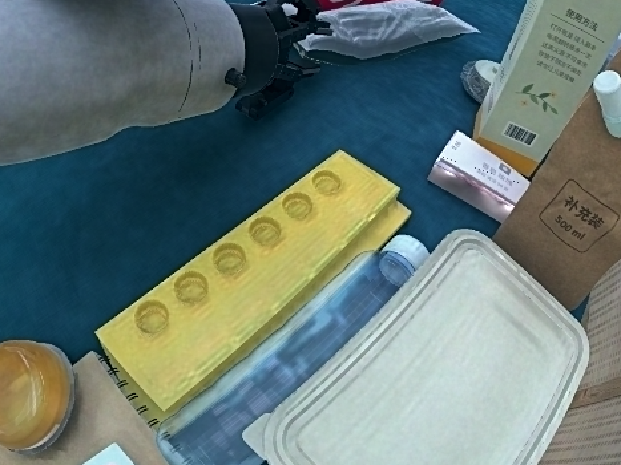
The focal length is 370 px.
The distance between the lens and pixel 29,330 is 21.1 centimeters.
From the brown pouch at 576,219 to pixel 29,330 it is 38.7 centimeters.
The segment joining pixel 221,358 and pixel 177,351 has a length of 2.6 centimeters.
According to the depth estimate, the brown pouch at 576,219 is 20.3 centimeters from the camera.
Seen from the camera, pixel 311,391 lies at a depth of 16.8 centimeters.
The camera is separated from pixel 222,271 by 23.6 centimeters.
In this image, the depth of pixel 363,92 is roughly 37.9 centimeters.
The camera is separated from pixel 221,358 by 20.4 centimeters.
